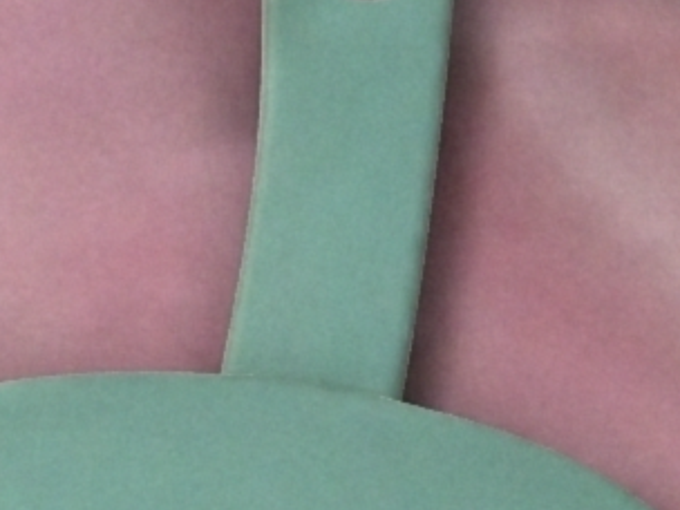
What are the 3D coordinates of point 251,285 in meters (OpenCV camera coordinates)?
(-0.010, 0.003, 0.609)

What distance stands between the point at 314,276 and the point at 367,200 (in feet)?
0.041

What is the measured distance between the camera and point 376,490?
0.591 metres

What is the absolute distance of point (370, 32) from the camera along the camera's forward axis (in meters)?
0.629

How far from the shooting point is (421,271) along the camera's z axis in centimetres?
61.3

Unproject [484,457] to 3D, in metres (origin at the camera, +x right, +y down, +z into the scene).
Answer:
(0.016, 0.022, 0.595)

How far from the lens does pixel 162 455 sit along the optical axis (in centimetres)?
59.1

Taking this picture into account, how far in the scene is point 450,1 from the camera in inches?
25.03

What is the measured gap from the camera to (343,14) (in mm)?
631

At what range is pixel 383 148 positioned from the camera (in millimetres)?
620

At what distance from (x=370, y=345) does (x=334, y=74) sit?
0.037 metres

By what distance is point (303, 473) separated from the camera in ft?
1.939

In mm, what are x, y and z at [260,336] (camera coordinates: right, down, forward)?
(-9, 9, 604)

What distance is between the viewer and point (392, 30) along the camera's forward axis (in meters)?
0.630
